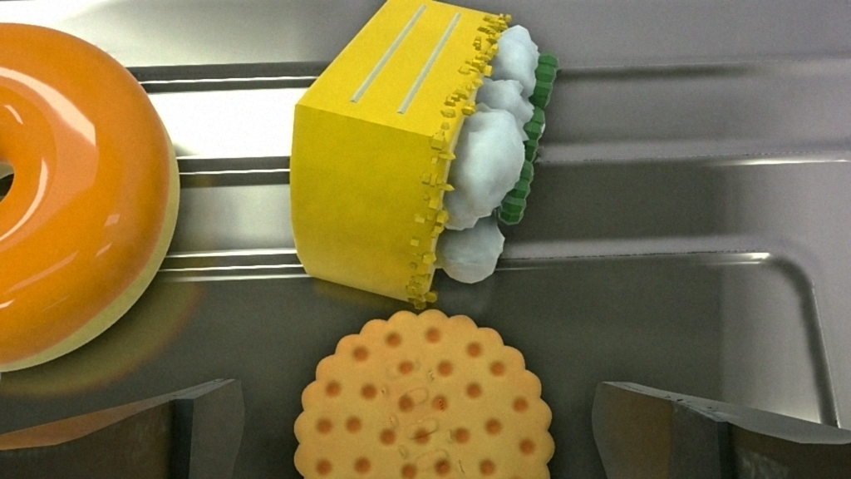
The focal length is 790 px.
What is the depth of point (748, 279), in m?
0.163
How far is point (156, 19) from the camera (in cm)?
18.5
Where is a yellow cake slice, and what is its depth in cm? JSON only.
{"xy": [385, 126], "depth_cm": 12.4}
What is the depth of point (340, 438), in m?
0.142
